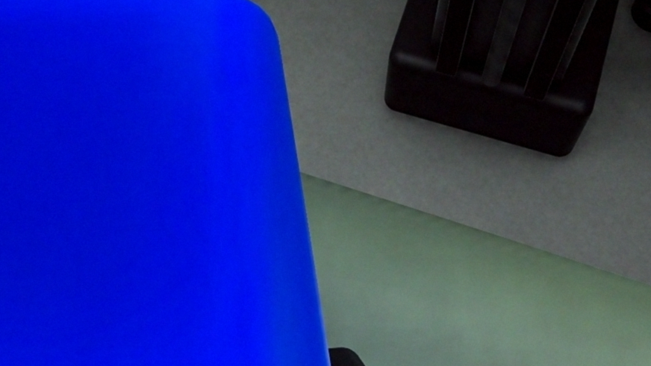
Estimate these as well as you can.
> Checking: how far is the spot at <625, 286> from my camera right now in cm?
22.6
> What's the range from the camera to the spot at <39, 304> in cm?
6.3
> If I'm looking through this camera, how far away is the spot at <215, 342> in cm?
6.3
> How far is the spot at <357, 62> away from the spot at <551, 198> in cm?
19.8
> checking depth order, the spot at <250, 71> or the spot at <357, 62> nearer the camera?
spot at <250, 71>
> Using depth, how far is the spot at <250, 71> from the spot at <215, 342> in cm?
2.0
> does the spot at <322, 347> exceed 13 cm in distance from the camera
no
